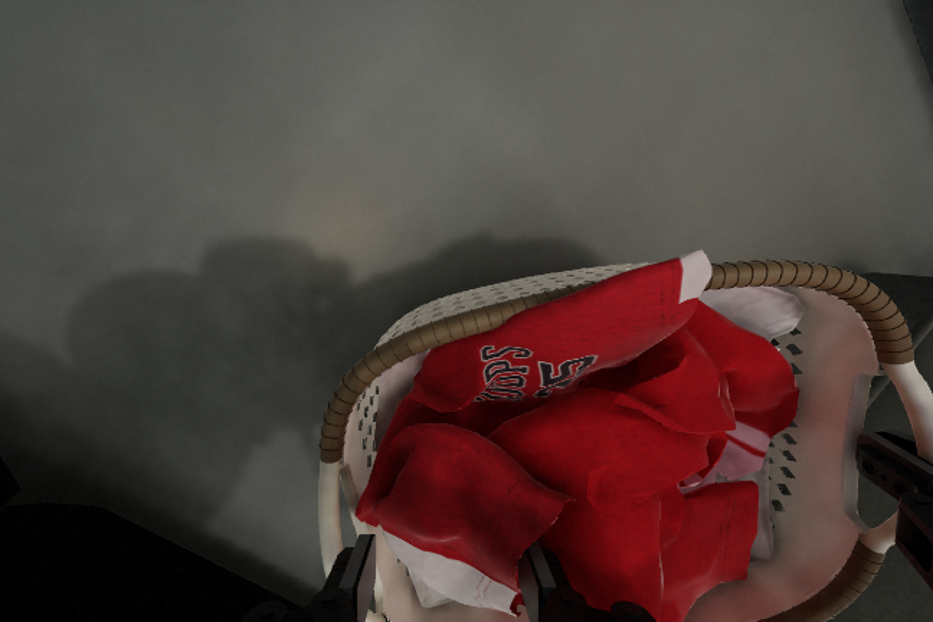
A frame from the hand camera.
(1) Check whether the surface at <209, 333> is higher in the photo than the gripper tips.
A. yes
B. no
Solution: A
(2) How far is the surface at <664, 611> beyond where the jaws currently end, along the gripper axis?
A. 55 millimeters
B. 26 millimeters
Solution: A
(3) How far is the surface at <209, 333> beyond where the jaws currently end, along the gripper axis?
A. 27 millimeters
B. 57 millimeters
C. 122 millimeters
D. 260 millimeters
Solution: C
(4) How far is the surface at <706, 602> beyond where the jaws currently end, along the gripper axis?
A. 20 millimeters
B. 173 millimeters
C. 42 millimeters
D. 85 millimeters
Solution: D
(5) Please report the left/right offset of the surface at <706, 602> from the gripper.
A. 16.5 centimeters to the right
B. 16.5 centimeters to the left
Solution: A
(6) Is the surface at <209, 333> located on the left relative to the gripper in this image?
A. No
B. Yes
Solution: B
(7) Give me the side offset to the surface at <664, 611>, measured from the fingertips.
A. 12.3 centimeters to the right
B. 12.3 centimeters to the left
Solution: A
